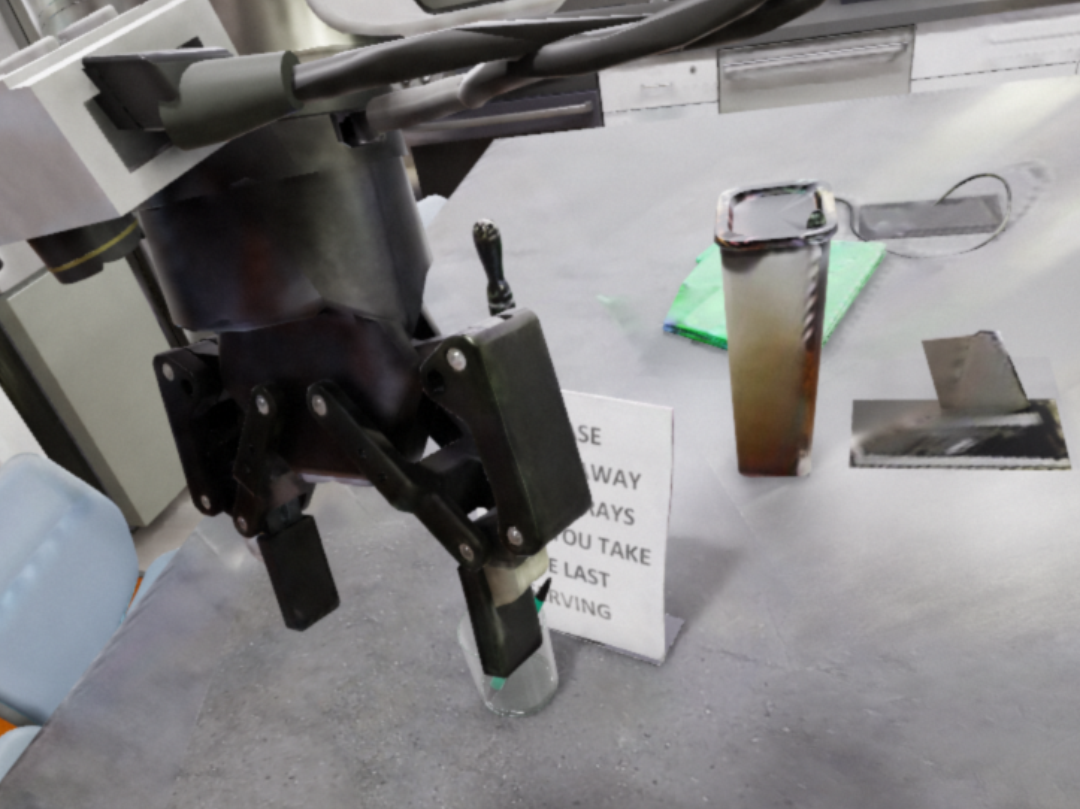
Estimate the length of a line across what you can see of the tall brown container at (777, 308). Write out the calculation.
Physical span ~ 8.9 cm
Opposite edges: (729, 364), (820, 357)
Span in pixels = sqrt((820 - 729)**2 + (364 - 357)**2) = 91 px
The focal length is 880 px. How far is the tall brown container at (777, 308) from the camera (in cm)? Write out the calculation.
Distance = focal length * physical span / span in pixels = 880 * 8.9 / 91 = 86.1 cm
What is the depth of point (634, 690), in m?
0.820
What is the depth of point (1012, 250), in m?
1.280
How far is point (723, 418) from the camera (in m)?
1.107
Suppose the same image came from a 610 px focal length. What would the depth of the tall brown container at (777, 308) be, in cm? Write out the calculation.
Distance = focal length * physical span / span in pixels = 610 * 8.9 / 91 = 59.7 cm
